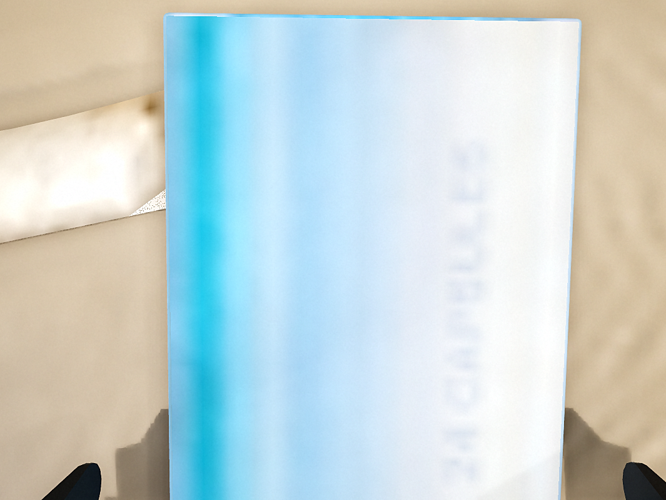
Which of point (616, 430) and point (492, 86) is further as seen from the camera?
point (616, 430)

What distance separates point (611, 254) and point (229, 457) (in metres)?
0.089

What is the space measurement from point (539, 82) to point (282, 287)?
0.056 metres

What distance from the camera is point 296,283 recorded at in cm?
9.9

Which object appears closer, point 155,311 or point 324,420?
point 324,420

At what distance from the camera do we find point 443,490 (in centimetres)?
10.2

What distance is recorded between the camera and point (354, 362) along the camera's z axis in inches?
3.95

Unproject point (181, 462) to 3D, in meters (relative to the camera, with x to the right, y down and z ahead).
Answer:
(-0.027, 0.038, 0.103)

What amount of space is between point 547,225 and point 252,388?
5.9 cm

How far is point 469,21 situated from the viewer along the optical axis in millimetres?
95

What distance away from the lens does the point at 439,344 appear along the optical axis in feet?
0.327

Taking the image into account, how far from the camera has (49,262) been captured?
12.6 cm

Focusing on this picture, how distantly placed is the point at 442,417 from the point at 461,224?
0.034m

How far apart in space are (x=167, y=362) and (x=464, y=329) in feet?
0.219

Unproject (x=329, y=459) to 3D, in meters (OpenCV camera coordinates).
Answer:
(-0.001, 0.037, 0.102)

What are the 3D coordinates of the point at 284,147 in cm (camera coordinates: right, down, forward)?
(-0.8, -1.7, 9.8)

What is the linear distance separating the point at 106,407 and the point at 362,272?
70 millimetres

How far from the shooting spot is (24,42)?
4.82 inches

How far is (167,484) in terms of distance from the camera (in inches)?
5.10

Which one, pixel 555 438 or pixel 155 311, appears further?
pixel 155 311

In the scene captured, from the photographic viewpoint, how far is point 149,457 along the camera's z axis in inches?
5.09
